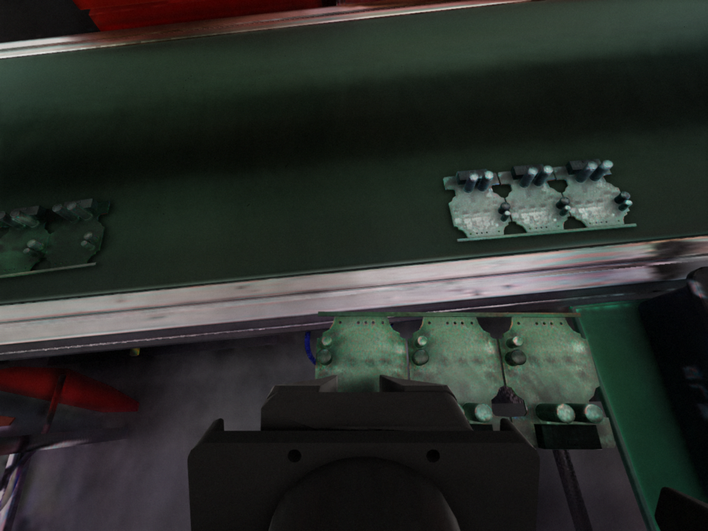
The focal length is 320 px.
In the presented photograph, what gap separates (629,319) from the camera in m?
0.307

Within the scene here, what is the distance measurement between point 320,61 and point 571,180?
36.3cm

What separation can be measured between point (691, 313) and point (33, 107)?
0.786m

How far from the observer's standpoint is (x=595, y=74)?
1.379 feet

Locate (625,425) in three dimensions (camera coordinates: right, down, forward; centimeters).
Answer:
(22.9, 13.5, 27.2)

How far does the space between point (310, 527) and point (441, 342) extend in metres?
0.157

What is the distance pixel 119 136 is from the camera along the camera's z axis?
0.420 metres

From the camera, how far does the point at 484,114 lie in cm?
40.2

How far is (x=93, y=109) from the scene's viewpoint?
443 millimetres

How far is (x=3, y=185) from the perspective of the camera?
0.397 meters

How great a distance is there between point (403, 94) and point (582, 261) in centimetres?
29.2

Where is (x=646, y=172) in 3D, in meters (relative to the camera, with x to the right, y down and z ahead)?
(0.322, -0.103, 0.356)

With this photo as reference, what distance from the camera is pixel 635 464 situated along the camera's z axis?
261mm

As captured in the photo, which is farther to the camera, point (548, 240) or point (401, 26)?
point (401, 26)

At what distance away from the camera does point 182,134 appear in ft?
1.364

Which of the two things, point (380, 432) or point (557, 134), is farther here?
point (557, 134)

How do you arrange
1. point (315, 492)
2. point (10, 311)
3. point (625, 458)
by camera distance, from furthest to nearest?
point (10, 311)
point (625, 458)
point (315, 492)
